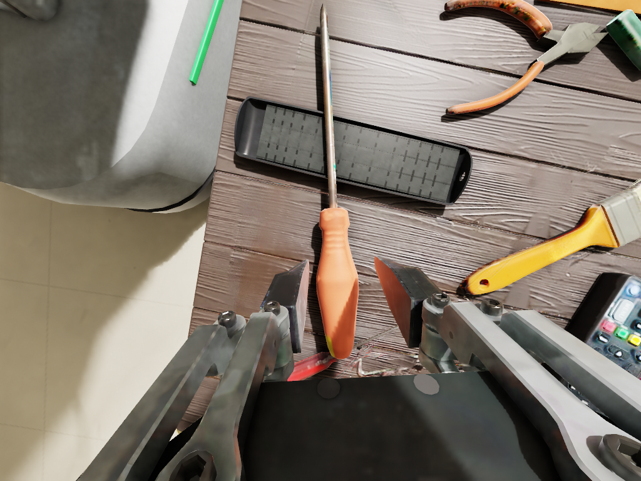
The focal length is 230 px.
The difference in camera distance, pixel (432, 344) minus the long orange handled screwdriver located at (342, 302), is -83 mm.
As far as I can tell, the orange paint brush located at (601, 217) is 167 mm from the camera.
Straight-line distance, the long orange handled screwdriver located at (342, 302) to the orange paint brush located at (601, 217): 199 mm.
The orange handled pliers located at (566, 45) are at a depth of 160 mm.
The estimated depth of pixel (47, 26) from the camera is 233 mm.
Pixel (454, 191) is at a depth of 169 mm.
